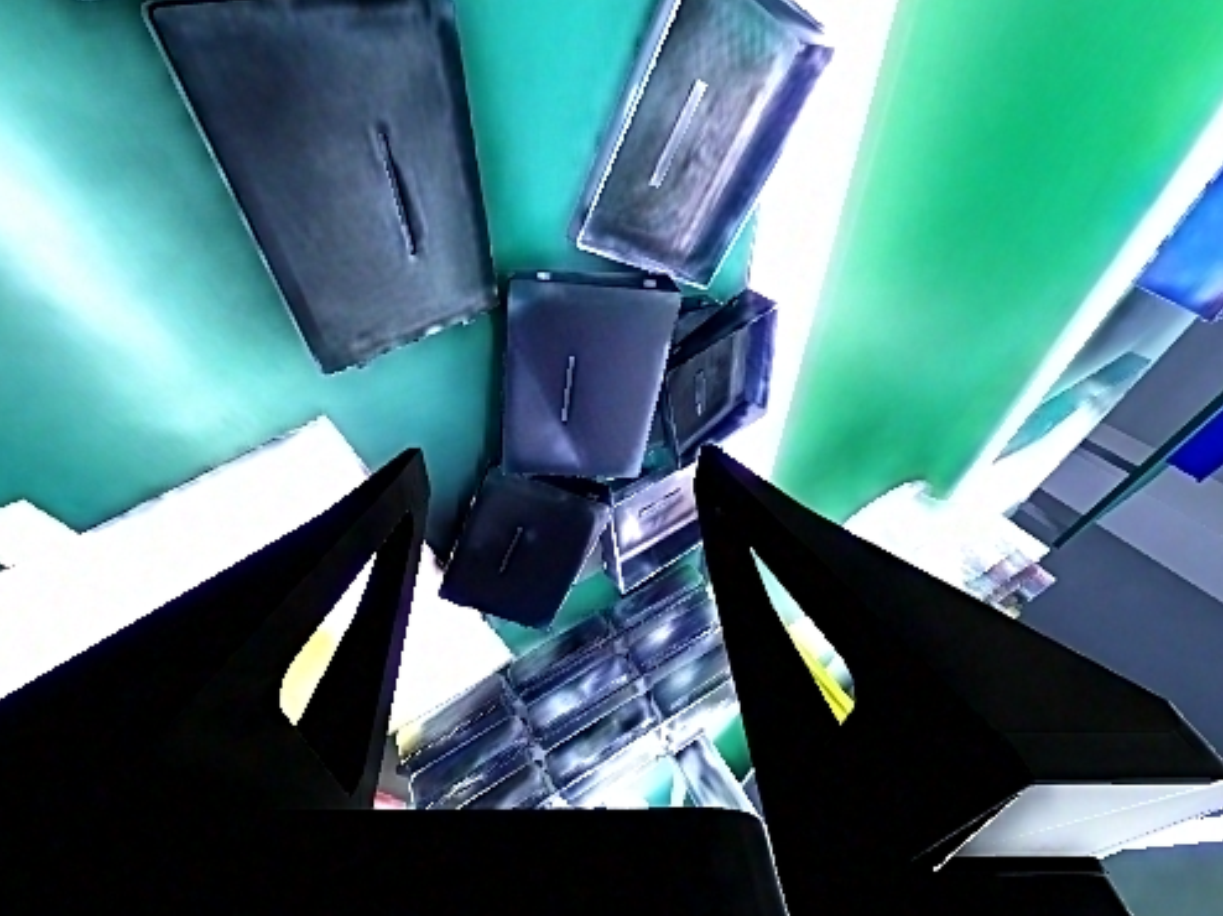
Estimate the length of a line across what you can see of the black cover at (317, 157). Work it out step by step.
True span ~ 5.6 cm
Edge pixels: (230, 194), (467, 95)
Span in the image = sqrt((467 - 230)**2 + (194 - 95)**2) = 257 px
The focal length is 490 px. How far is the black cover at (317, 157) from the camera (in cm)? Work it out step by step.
Depth = focal length * true span / span in the image = 490 * 5.6 / 257 = 10.7 cm
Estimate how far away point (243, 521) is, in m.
0.166
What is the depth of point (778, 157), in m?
0.156
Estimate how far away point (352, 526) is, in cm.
7.8
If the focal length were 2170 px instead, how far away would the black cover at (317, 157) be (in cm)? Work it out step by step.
Depth = focal length * true span / span in the image = 2170 * 5.6 / 257 = 47.3 cm
